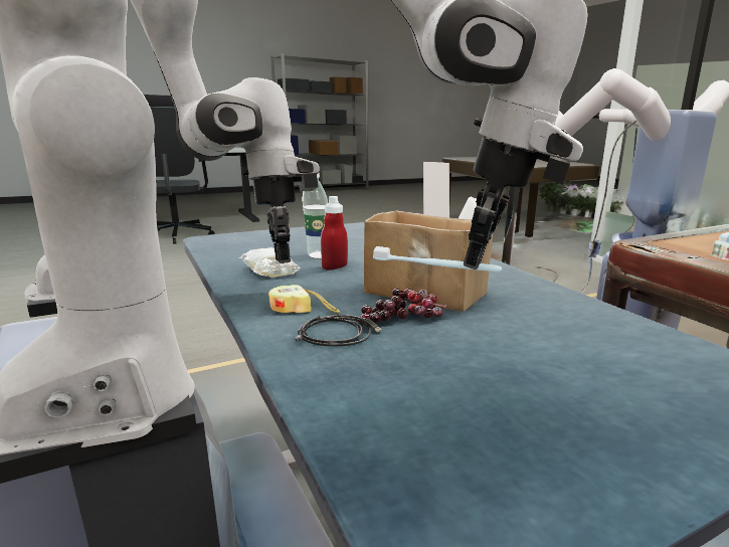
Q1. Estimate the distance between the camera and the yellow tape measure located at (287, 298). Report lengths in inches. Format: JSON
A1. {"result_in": 37.7}

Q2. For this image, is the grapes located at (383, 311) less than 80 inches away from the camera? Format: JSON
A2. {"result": true}

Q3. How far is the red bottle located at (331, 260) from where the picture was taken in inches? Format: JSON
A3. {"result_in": 47.8}

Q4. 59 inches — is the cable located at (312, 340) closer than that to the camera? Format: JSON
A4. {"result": true}

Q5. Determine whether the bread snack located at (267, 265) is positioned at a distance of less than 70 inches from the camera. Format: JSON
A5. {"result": true}

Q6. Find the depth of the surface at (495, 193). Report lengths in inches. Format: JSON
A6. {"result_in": 24.6}

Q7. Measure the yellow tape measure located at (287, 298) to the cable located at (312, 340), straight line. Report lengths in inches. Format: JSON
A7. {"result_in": 5.8}

